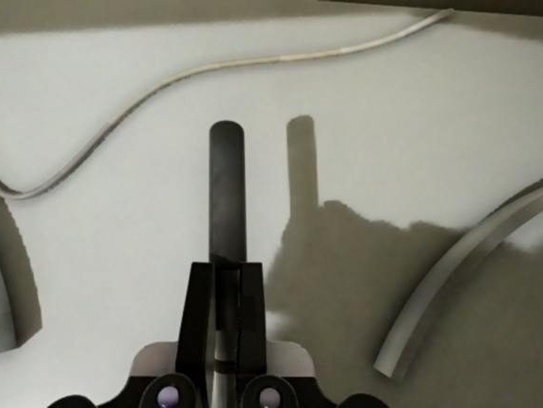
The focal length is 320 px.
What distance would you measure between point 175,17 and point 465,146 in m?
0.200

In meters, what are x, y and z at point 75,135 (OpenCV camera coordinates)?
(-0.119, -0.041, 0.185)

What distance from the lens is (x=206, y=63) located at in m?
0.202

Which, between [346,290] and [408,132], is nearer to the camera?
[346,290]

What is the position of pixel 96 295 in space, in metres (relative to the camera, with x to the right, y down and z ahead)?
(-0.094, 0.049, 0.164)

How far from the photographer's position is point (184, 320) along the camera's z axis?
85mm

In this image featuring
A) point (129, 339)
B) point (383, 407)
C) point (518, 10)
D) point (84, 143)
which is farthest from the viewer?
point (518, 10)

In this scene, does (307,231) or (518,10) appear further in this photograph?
(518,10)

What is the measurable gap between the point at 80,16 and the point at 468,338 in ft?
0.989

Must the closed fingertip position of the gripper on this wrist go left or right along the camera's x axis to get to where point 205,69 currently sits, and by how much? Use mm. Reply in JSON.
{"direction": "left", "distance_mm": 26}

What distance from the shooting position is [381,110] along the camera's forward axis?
0.665 feet

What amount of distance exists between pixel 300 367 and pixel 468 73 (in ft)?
0.704

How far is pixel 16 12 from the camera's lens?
0.202 metres

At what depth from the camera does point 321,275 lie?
176 mm

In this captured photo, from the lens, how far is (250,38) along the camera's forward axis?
0.209 metres

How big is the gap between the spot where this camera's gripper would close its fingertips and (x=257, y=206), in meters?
0.076

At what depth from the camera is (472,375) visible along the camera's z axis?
17.0 cm

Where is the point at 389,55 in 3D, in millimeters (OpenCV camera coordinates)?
(75, -95, 213)

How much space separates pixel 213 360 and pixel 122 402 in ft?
0.099

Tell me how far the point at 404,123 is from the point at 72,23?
224 millimetres

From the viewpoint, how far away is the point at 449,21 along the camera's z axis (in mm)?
222

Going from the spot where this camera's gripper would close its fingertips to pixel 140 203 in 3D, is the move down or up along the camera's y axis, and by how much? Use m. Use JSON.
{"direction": "up", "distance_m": 0.029}

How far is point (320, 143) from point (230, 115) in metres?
0.057

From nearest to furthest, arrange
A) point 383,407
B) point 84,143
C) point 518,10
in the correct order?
1. point 383,407
2. point 84,143
3. point 518,10

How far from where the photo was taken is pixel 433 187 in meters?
0.193

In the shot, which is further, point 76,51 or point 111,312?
point 76,51

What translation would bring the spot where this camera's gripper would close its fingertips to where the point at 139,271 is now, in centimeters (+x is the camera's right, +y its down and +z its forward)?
(-5.7, 0.8, 5.7)
